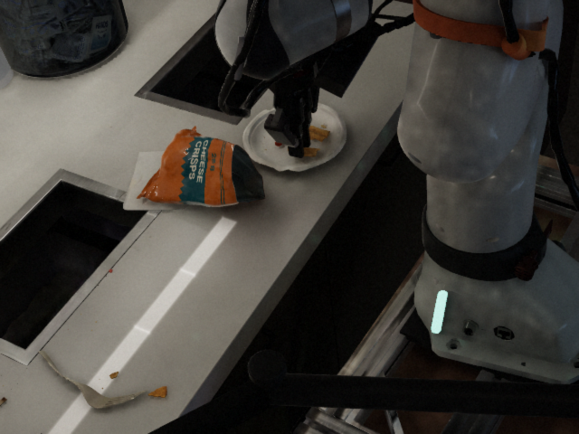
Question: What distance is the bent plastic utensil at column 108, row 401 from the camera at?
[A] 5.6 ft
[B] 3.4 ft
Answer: B

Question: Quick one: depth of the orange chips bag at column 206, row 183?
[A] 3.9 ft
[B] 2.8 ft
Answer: A

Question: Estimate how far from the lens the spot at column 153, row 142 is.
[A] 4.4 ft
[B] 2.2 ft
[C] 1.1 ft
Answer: A

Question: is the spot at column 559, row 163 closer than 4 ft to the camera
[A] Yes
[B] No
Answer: A

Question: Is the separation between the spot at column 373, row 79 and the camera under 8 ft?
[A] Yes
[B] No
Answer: A

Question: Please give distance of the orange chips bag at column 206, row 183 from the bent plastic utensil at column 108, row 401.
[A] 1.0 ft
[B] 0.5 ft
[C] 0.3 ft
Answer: A

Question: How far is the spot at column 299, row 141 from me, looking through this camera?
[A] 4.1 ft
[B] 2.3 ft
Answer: A

